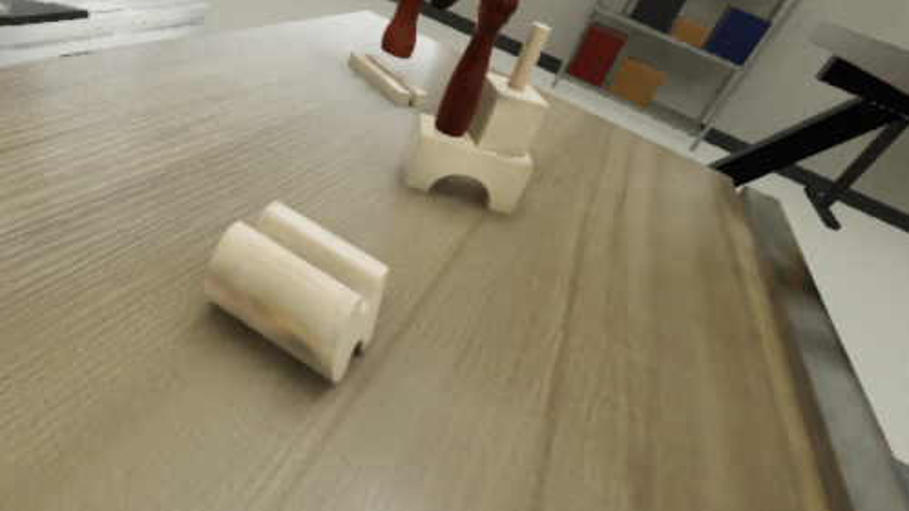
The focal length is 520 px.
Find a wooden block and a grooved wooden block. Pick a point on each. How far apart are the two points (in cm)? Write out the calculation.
Wooden block: pixel (426, 159), depth ≈ 27.4 cm
Grooved wooden block: pixel (316, 322), depth ≈ 15.0 cm
Gap in the image plane ≈ 9.0 cm
Depth gap = 27.4 - 15.0 = 12.4 cm
Straight-line distance = √(gap in the image plane² + depth gap²) = √(9.0² + 12.4²) = 15.3 cm
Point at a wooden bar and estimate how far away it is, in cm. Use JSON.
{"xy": [360, 66], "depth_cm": 39.2}
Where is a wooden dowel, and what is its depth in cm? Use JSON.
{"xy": [526, 53], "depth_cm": 25.5}
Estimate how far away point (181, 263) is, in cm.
18.8
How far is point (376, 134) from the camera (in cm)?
32.5
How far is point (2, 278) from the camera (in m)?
0.160
